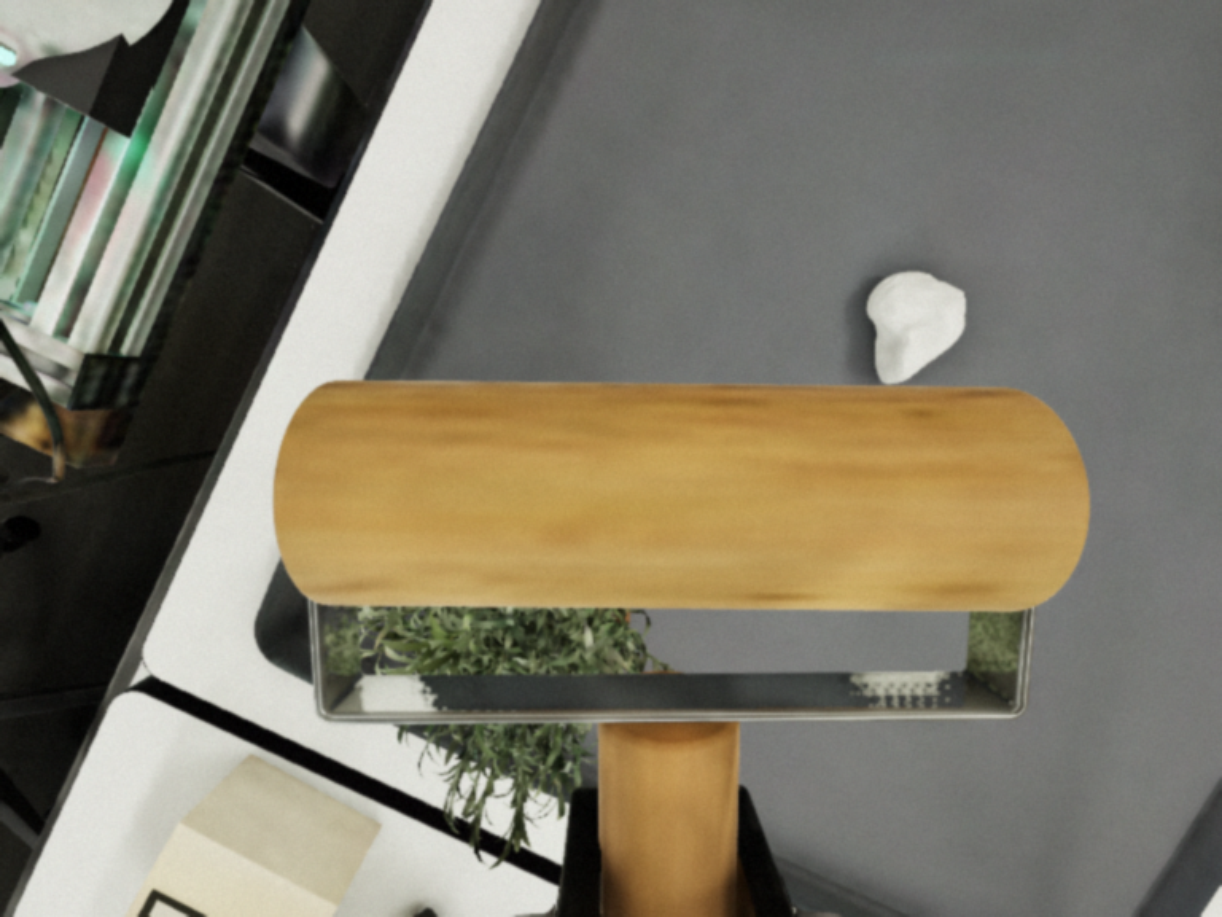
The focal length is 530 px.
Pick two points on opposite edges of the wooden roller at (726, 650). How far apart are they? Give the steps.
Actual size ≈ 12.8 cm
Opposite edges: (310, 646), (1032, 653)
Size in pixels = √((1032 - 310)² + (653 - 646)²) = 722 px
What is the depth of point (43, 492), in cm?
60.7
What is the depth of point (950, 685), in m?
0.100
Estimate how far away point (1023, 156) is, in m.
0.309
